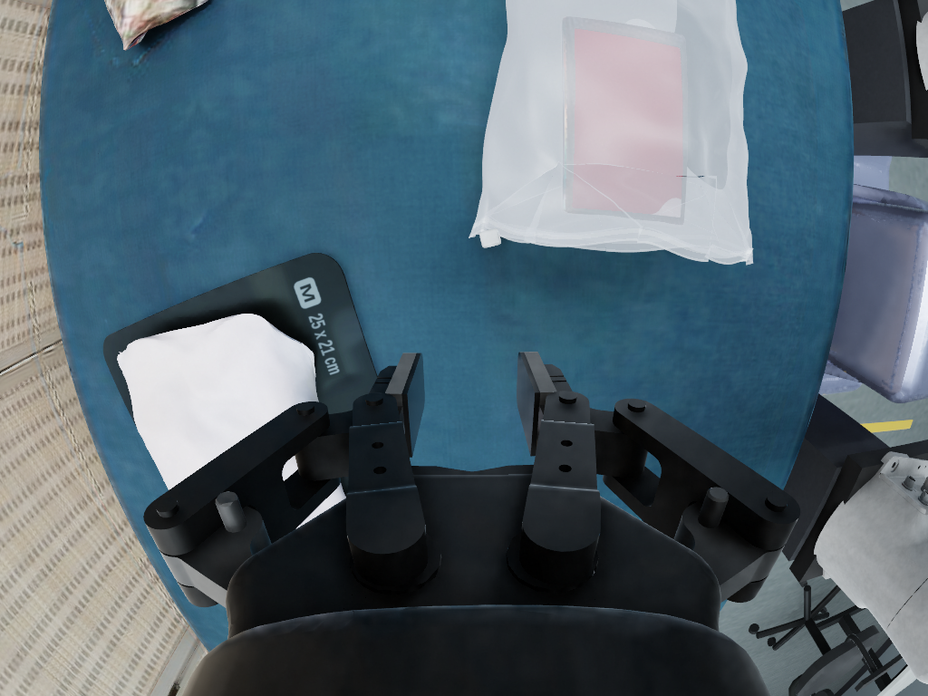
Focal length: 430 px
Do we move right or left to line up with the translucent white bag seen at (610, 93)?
My answer: right.

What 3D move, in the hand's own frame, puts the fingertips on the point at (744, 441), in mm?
It's 237 mm to the right, 117 mm down and 125 mm forward.

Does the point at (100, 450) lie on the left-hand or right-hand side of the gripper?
Going by the photo, left.

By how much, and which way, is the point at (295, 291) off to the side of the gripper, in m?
0.12 m to the left.

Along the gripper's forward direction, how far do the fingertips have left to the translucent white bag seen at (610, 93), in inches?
The translucent white bag seen at (610, 93): 3 in.

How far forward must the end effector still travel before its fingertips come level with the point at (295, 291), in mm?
Approx. 125 mm.

